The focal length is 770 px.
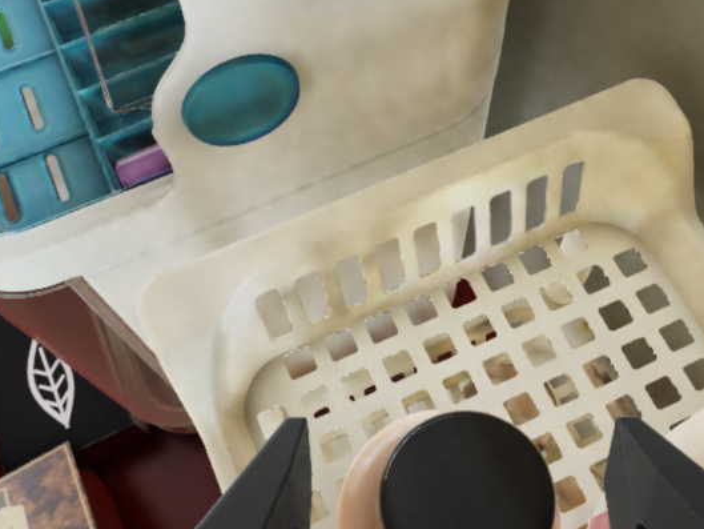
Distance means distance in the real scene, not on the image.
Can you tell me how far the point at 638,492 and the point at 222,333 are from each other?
0.13 m

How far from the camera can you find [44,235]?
28.5 cm

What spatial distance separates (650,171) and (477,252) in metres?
0.06

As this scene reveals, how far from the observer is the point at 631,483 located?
0.328ft

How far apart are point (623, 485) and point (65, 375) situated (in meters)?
0.49

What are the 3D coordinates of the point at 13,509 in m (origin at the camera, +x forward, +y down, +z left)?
(0.472, 0.147, 0.202)

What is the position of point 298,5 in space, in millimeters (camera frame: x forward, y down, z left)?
(232, -76, 16)

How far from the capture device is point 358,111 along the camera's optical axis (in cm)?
29.1

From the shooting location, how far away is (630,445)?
101 mm

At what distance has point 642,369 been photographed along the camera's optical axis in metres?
0.23

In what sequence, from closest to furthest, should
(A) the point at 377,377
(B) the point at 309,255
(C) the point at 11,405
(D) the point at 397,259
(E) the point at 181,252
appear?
(B) the point at 309,255
(A) the point at 377,377
(E) the point at 181,252
(D) the point at 397,259
(C) the point at 11,405

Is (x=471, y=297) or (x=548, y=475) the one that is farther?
(x=471, y=297)

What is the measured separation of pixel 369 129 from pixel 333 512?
0.15m

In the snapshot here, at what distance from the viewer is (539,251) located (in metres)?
0.43

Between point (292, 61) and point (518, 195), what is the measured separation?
85mm

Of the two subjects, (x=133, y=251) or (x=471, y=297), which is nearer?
(x=133, y=251)

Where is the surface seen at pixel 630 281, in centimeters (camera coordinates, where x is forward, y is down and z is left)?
(24.7, 0.6, -9.1)

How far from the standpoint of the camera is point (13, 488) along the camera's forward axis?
485 millimetres

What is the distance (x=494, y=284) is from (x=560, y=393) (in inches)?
6.60

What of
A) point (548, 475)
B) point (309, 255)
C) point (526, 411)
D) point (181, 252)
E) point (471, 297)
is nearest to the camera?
point (548, 475)

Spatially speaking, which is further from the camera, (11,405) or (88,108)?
(11,405)

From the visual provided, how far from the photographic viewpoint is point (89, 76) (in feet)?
1.09

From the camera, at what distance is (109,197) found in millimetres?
291
